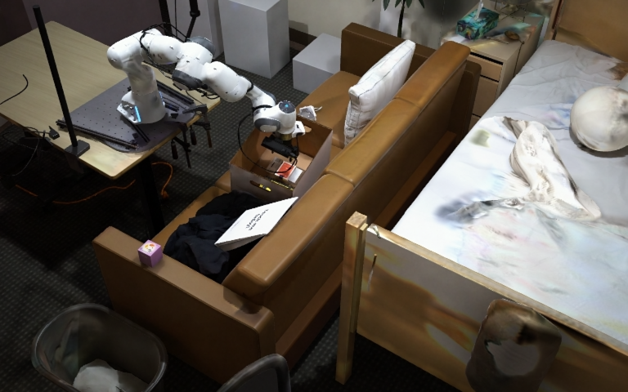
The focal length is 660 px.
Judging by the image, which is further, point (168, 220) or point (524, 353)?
point (168, 220)

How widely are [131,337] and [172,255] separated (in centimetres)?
40.6

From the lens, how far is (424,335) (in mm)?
2377

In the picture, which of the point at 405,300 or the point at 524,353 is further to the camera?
the point at 405,300

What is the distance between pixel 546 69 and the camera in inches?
136.26

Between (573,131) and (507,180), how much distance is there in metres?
0.422

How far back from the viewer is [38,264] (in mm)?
3400

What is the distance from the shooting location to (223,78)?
8.287ft

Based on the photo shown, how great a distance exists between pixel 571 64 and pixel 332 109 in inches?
50.69

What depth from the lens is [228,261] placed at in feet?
8.446

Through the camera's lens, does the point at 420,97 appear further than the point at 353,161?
Yes

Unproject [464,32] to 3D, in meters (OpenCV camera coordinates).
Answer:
(0.801, -0.871, 3.522)

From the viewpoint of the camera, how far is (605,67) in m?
3.498

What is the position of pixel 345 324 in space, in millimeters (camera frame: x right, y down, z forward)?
(123, 503, 2591)

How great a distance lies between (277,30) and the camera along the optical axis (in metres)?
4.401

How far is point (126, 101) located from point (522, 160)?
5.685ft

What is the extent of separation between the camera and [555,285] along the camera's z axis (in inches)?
96.18
